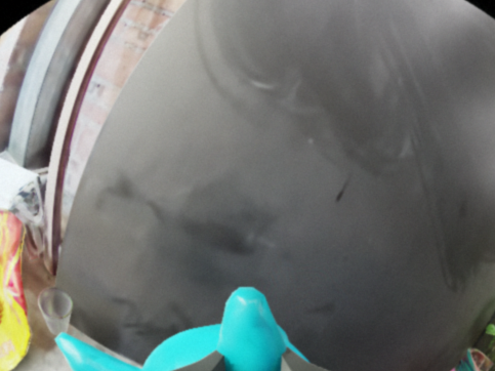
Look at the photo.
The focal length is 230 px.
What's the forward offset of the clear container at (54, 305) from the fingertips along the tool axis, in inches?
approximately 7.8 in
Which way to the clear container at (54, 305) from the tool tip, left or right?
left
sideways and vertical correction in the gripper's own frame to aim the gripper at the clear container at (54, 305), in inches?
left by 15.0 in, down by 5.1 in
